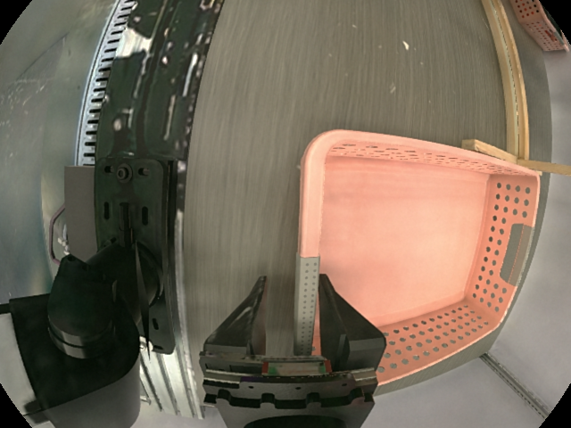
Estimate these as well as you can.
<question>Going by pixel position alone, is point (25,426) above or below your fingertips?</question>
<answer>below</answer>
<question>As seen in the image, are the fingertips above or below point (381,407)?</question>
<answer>above</answer>
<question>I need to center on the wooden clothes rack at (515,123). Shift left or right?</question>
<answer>right</answer>
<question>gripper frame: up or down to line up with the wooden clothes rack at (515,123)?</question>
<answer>up</answer>
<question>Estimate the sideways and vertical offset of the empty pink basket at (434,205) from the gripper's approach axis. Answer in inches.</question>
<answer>right 6.4 in and up 2.2 in</answer>
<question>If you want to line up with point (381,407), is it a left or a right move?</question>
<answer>right</answer>
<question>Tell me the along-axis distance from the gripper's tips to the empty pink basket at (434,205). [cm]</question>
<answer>approximately 6.3 cm</answer>
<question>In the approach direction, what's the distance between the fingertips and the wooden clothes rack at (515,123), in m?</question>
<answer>approximately 0.076 m</answer>
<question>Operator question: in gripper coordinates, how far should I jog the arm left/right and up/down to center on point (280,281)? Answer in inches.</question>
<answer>left 0.4 in and down 0.6 in</answer>
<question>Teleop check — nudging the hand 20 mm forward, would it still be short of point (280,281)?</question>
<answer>yes</answer>
